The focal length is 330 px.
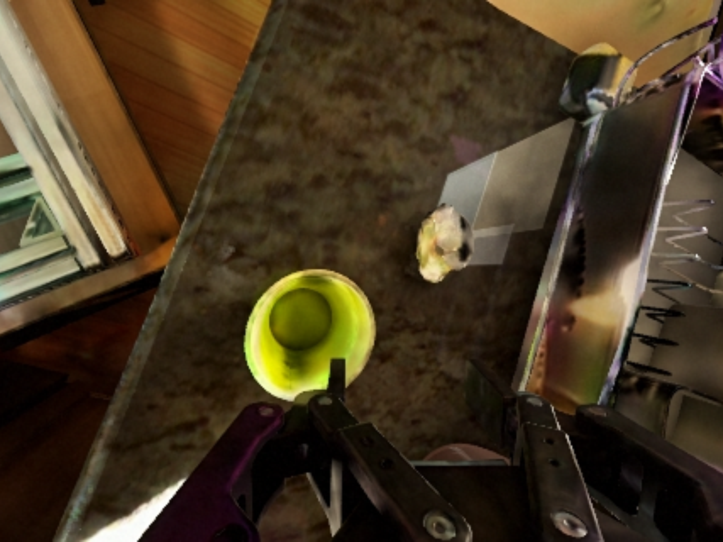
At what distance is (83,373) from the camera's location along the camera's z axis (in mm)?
1005

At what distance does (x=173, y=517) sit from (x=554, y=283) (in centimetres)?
33.8

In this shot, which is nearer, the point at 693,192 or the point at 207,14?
the point at 693,192

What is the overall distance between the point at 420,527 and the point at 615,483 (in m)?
0.09

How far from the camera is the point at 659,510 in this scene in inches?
3.66

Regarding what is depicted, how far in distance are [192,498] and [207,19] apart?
56.11 inches

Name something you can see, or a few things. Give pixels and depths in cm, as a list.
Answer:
- dish rack (610,251): 27.6 cm
- yellow green cup (312,319): 28.7 cm
- crumpled paper towel (442,236): 28.0 cm

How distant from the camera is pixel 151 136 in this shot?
1.05 m

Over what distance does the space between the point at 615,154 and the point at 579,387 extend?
0.682ft

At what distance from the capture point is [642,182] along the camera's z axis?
0.27m

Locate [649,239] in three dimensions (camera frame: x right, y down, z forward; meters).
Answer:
(0.214, -0.024, 0.250)

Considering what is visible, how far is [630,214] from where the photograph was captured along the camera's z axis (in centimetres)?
27.1

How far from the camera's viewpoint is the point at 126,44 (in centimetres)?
102.4

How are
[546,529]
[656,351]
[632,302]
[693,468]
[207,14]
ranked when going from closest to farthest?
[546,529]
[693,468]
[632,302]
[656,351]
[207,14]

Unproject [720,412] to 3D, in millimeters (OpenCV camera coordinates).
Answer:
(361, 142, 339)

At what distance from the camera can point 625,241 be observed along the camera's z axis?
26.7 centimetres

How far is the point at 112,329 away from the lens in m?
1.02

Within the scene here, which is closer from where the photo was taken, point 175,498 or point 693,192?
point 175,498
